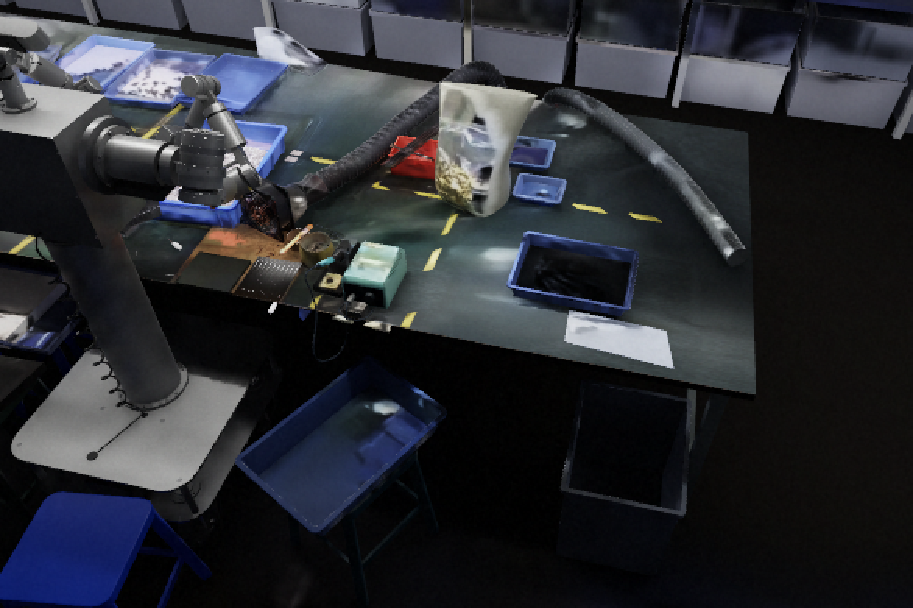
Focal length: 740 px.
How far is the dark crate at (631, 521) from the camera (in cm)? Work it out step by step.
Actual size: about 54.2 cm
Edges: (609, 565), (644, 389)
Size in the image = sqrt((644 - 609)^2 + (565 - 389)^2) = 179 px
Distance = focal length * actual size / size in the image = 740 * 54.2 / 179 = 224.1 cm
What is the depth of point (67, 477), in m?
2.12
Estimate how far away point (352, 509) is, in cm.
188.8
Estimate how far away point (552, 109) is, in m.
2.79
